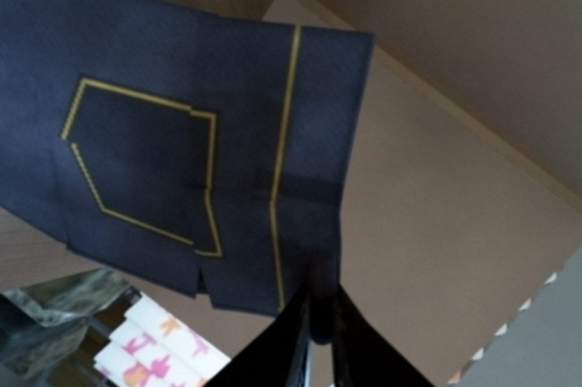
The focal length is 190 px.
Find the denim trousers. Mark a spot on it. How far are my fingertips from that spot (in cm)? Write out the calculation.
Where the fingertips would meet: at (321, 294), depth ≈ 9.3 cm
Denim trousers: at (165, 175), depth ≈ 9.5 cm
Ahead = object depth - fingertip depth = 9.5 - 9.3 = 0.2 cm
Right of the fingertips ≈ -7.7 cm
Down from the fingertips ≈ -5.7 cm
Straight-line distance = √(ahead² + right² + down²) = √(0.2² + (-7.7)² + (-5.7)²) = 9.6 cm
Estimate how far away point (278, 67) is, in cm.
7.8
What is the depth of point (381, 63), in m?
0.39
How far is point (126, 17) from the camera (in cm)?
8.1
